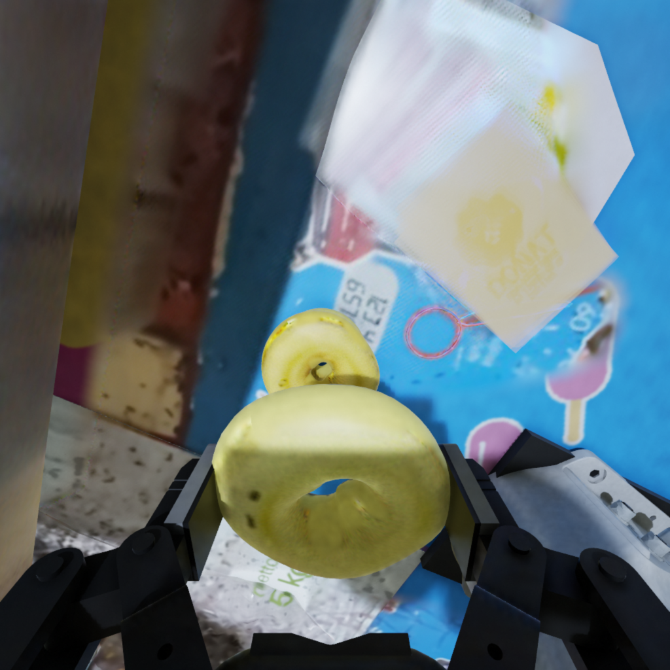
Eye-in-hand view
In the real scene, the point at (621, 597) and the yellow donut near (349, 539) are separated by 7.4cm, point to point.
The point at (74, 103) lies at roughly 8.7cm from the camera.
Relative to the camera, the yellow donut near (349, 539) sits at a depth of 11.9cm.
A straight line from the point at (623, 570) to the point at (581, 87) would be 26.7cm long.
